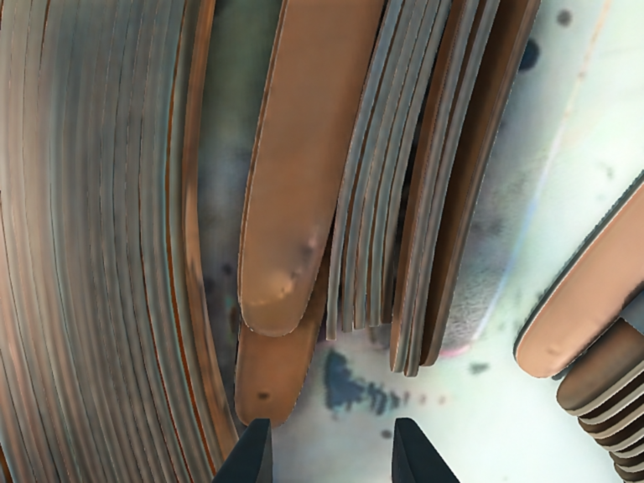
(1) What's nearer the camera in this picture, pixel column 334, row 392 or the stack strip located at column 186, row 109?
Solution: the stack strip located at column 186, row 109
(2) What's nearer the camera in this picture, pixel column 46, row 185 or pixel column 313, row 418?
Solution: pixel column 46, row 185
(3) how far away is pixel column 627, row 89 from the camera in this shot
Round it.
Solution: 6 inches or so.
